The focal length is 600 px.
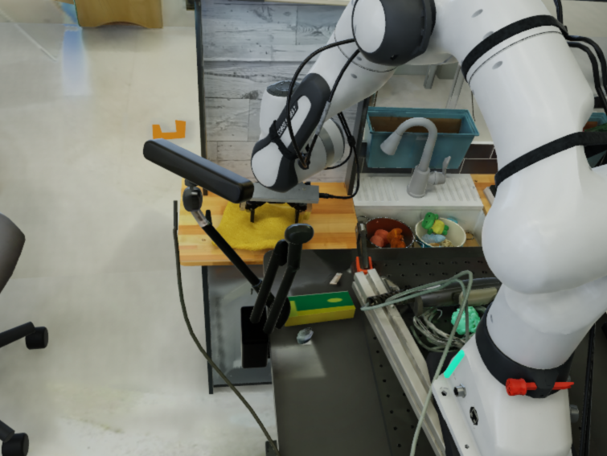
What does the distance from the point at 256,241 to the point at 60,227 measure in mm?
1081

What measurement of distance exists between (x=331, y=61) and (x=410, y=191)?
63.3 centimetres

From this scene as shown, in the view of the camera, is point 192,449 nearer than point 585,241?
No

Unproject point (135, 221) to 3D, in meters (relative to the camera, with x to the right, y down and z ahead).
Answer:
(-0.585, -0.023, 2.118)

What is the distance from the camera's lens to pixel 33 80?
266.2 cm

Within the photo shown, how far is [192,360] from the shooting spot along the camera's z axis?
68.82 inches

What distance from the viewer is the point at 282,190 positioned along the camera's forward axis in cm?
104.1

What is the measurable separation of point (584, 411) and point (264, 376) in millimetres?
1038

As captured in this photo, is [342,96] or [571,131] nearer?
[571,131]

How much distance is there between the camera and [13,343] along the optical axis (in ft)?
5.726

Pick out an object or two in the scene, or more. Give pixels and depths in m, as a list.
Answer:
- tap spout (390,141): 1.332 m

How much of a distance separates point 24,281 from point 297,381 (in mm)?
1313

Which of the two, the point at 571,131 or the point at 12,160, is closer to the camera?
the point at 571,131

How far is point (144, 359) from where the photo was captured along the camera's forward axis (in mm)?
1739

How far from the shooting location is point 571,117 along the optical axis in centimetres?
57.1

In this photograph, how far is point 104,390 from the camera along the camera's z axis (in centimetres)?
166.4

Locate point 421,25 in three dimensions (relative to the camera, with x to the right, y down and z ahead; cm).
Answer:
(13.4, -23.0, 66.8)

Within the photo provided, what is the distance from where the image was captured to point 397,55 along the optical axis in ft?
2.294
